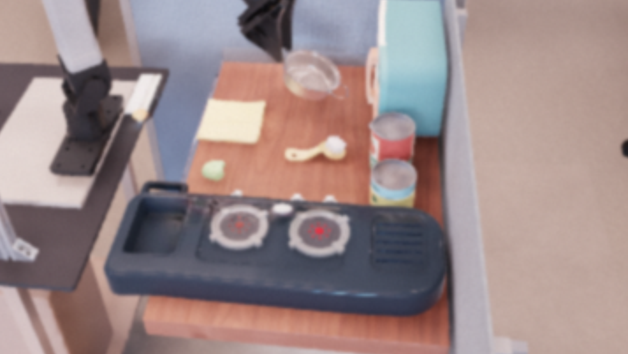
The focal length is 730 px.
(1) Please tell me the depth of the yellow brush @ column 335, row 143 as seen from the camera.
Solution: roughly 3.8 ft
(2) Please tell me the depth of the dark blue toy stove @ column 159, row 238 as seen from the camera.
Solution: roughly 3.4 ft
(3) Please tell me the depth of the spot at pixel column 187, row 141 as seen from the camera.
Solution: roughly 5.7 ft
